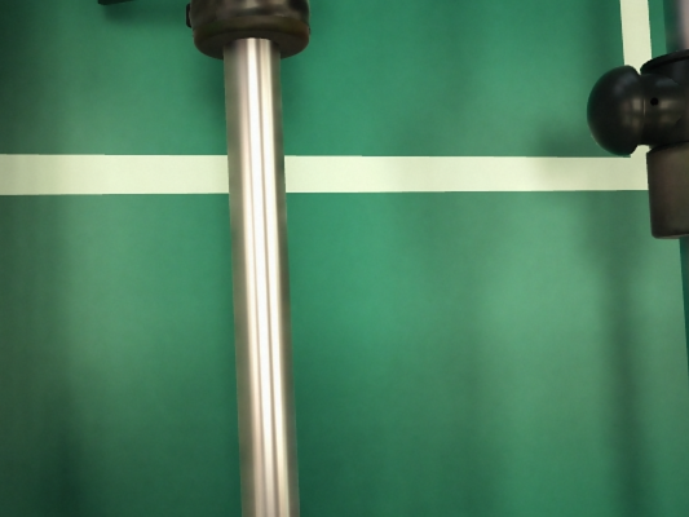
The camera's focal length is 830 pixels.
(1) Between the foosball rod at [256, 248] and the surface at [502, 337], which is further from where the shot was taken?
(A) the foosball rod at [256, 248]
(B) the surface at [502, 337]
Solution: B
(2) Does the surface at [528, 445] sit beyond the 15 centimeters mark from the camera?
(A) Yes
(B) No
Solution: A
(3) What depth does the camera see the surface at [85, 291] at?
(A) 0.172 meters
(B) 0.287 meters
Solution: B
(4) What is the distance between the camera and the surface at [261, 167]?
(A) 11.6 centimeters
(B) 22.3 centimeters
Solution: B
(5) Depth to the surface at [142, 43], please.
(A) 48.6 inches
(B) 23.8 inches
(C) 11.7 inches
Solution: C
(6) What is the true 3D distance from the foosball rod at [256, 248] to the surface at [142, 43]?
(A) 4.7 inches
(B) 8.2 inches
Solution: A
